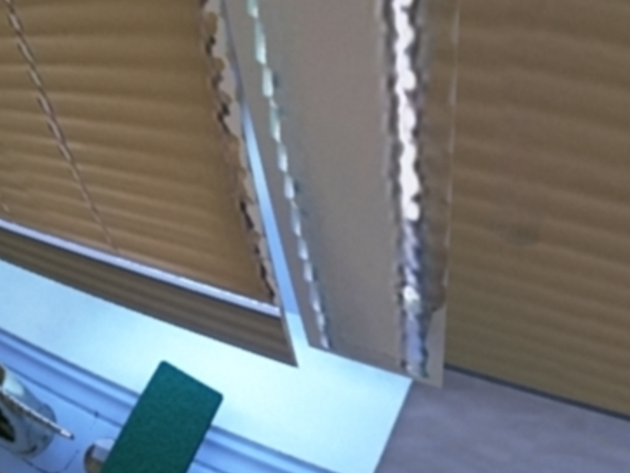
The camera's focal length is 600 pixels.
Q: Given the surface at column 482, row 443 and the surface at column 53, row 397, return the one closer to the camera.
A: the surface at column 482, row 443
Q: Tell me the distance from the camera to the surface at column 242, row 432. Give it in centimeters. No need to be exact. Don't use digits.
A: thirty-nine centimetres
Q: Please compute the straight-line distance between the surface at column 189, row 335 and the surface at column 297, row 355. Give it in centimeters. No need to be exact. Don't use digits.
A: nine centimetres
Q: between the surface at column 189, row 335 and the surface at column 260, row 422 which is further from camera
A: the surface at column 189, row 335
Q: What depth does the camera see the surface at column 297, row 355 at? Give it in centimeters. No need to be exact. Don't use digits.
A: forty-three centimetres
